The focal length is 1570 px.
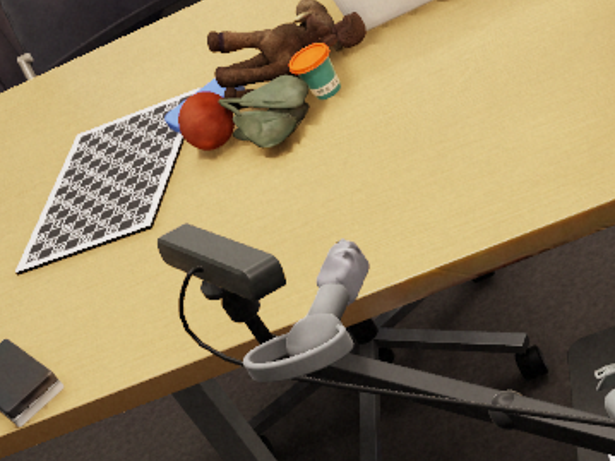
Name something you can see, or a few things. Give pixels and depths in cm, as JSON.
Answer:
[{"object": "brown plush toy", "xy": [309, 28], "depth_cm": 208.5}, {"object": "board eraser", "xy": [14, 372], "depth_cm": 183.7}, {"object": "teal tub", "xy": [319, 79], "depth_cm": 200.7}]

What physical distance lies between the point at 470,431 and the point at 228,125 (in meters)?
1.14

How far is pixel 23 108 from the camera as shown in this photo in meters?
2.52

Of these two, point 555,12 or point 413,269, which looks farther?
point 555,12

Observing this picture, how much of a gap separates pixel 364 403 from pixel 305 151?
3.719ft

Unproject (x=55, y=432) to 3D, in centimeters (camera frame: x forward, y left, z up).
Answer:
(179.5, 28.5, -22.9)

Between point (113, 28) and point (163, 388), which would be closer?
point (163, 388)

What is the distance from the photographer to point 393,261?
1671mm

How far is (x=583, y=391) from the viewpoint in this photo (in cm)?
156.9

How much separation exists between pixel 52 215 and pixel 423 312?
1.33m

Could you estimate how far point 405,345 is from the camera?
10.052ft

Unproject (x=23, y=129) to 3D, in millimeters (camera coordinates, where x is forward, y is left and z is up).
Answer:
(2453, 437, 155)

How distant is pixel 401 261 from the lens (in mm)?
1662

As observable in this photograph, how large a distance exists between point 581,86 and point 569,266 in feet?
4.91

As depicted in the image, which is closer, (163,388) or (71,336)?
(163,388)

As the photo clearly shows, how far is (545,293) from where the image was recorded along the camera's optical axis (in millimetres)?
3176

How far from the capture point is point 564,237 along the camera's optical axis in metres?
1.59

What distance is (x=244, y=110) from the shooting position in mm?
2123
